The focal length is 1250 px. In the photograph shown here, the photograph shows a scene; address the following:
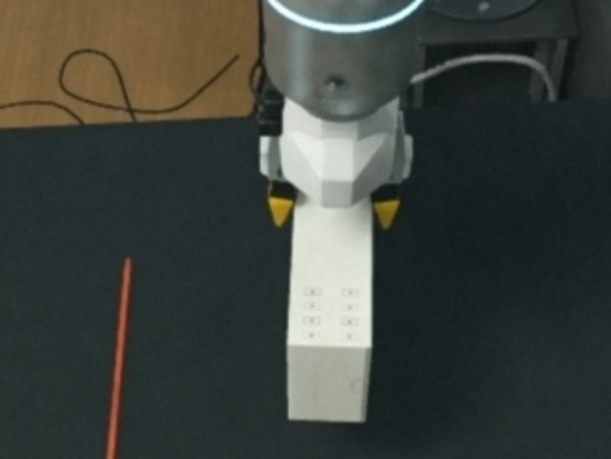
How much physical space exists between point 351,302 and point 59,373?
344 millimetres

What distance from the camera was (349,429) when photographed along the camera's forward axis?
109.4 cm

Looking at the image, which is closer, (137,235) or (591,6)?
(137,235)

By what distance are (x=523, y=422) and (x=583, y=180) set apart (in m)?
0.285

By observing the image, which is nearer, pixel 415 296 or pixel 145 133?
pixel 415 296

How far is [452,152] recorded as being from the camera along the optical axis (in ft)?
4.231

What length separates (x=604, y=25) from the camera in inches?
72.42

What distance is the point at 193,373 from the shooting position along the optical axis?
1.135 meters

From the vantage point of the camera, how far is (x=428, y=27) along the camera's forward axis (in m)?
1.988

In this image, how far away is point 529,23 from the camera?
1.983 meters

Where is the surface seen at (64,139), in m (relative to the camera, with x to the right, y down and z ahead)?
(-0.257, -0.096, 1.322)

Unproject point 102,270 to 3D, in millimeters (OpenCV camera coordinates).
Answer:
(-199, 40, 1212)

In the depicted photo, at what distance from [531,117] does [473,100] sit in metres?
0.819

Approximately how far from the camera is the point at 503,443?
1081mm

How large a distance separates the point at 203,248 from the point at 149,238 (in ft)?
0.186

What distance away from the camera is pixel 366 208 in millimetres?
985

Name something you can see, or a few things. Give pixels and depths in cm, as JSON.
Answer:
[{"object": "long white box", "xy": [325, 381], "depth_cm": 94.7}, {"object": "thin red strand", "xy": [115, 409], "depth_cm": 111.2}]

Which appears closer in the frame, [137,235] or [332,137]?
[332,137]
